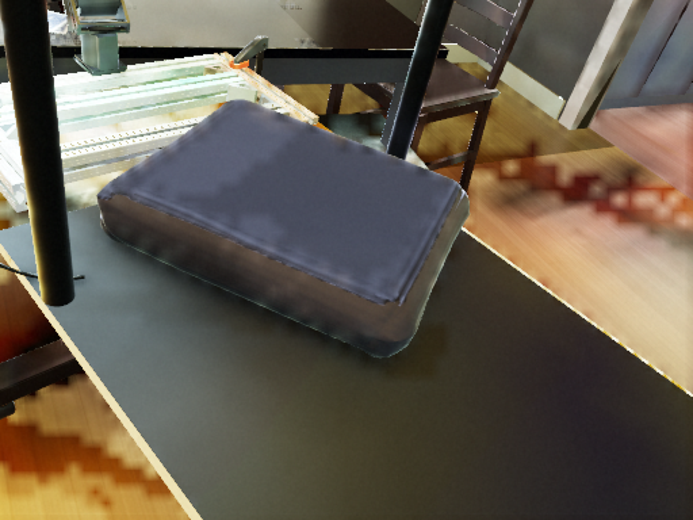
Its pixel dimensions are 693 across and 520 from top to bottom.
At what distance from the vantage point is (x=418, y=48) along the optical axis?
89.9 centimetres

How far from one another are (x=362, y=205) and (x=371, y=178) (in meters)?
0.072

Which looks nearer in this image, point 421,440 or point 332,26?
point 421,440

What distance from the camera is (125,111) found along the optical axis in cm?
102.1

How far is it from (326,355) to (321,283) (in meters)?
0.089

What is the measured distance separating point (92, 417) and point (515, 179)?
1964mm

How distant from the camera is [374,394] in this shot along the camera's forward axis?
69.0 cm

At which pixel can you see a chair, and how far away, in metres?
(439, 103), 1.994 metres

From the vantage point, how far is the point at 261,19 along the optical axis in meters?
1.469

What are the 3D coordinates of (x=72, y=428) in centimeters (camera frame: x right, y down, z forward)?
(-60.9, 37.5, 137.9)

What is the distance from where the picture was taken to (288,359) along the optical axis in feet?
2.306

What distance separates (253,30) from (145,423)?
105.2cm

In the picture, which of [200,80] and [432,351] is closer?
[432,351]

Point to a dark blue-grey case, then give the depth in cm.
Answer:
(234, 184), 78.9 cm

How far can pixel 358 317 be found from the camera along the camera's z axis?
67.9cm

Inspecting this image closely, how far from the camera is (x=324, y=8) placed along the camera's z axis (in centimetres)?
162.1

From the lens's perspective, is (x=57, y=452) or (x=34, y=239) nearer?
(x=34, y=239)

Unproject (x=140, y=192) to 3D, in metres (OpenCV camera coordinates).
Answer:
(-0.246, -0.080, 0.740)

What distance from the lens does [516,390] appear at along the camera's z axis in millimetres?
740
